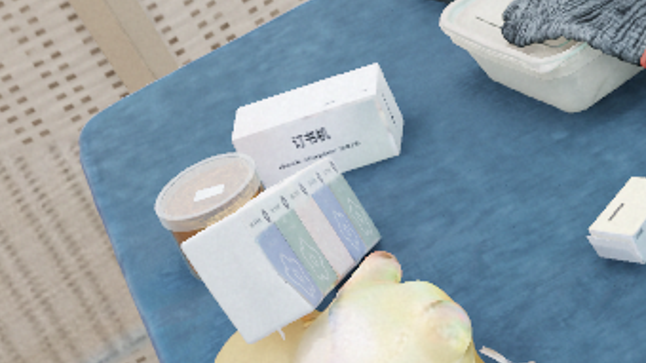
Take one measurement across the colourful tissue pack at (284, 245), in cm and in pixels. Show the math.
True span ≈ 7.7 cm
Edges: (254, 199), (320, 301)
Span in the image = √((320 - 254)² + (301 - 199)²) = 121 px
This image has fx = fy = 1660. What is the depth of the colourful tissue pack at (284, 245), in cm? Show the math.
Depth = focal length · true span / span in the image = 1660 · 7.7 / 121 = 105.6 cm
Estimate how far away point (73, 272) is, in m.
2.10
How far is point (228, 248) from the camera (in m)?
1.00
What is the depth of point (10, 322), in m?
2.11
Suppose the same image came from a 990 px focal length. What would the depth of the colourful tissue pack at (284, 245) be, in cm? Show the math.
Depth = focal length · true span / span in the image = 990 · 7.7 / 121 = 63.0 cm
